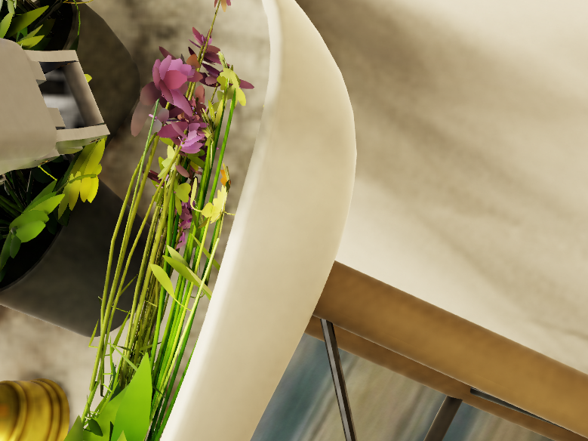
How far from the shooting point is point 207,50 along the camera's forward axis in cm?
81.5

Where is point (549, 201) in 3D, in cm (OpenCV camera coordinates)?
(15.7, -1.1, 101.0)

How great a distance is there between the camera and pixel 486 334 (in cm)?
88.4

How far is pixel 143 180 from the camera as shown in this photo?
74.9 centimetres

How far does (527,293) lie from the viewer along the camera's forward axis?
4.271 feet

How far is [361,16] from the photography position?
2.771 feet

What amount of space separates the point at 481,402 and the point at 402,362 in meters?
0.13

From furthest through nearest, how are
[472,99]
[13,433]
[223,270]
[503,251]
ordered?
[503,251], [472,99], [13,433], [223,270]

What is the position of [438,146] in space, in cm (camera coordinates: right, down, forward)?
(8.9, -4.6, 101.3)

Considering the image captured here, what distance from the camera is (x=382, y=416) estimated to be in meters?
1.77

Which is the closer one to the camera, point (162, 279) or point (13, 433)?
point (162, 279)

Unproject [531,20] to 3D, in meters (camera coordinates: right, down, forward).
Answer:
(0.105, -0.089, 0.729)

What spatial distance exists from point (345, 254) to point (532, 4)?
0.84 meters

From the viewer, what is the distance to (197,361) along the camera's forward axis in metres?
0.67

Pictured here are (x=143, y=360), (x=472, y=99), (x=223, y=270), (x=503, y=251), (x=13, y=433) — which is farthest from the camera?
(x=503, y=251)

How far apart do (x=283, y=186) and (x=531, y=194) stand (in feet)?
1.16

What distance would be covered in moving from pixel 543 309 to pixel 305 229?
655mm

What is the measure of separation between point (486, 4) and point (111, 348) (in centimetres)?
23.0

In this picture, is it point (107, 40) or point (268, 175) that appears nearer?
point (268, 175)

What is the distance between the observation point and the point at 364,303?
83.9 cm

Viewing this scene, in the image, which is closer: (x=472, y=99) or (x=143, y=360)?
(x=143, y=360)

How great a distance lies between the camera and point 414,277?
1475 mm

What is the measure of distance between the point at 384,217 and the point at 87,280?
51.4cm
